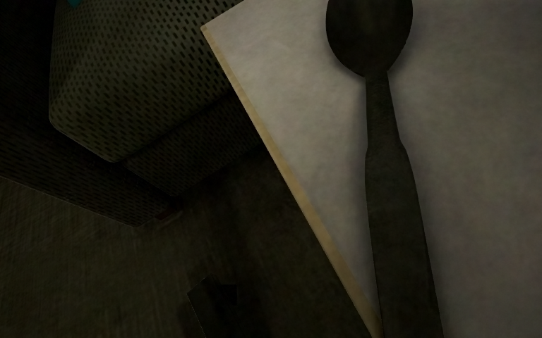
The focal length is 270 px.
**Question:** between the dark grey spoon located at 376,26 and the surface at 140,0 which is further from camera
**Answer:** surface at 140,0

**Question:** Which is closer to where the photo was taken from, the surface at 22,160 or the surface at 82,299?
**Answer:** surface at 22,160

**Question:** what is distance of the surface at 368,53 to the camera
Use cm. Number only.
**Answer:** 23.4

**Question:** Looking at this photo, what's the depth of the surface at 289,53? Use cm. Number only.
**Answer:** 27.1

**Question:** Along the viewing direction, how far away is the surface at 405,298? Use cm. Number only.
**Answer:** 12.9

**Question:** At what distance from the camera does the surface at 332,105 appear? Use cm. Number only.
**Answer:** 22.2

